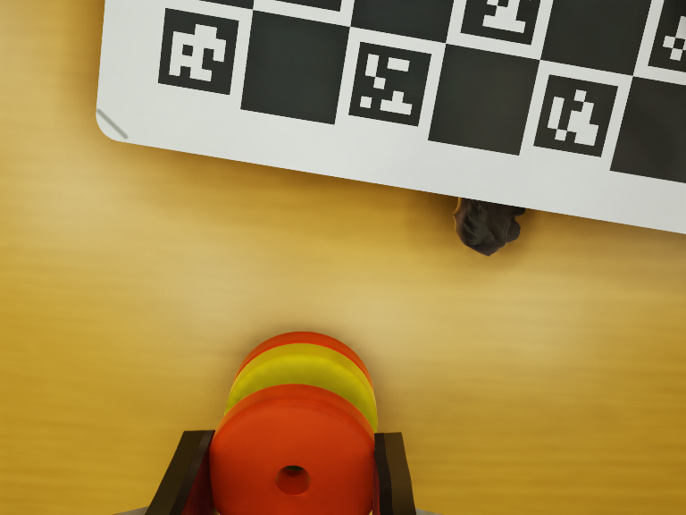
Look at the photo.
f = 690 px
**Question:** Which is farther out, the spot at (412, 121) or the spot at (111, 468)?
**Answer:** spot at (111, 468)

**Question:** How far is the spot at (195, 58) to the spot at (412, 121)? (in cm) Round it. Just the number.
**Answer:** 5

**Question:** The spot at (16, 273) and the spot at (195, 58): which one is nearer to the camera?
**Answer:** spot at (195, 58)

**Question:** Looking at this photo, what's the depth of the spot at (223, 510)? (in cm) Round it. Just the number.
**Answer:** 15

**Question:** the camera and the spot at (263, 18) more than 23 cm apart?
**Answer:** No

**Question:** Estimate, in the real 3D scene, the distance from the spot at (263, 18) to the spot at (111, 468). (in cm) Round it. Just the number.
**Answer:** 13

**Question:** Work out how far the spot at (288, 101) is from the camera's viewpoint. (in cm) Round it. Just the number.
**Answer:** 14

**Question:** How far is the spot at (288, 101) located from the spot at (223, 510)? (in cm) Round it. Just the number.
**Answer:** 9

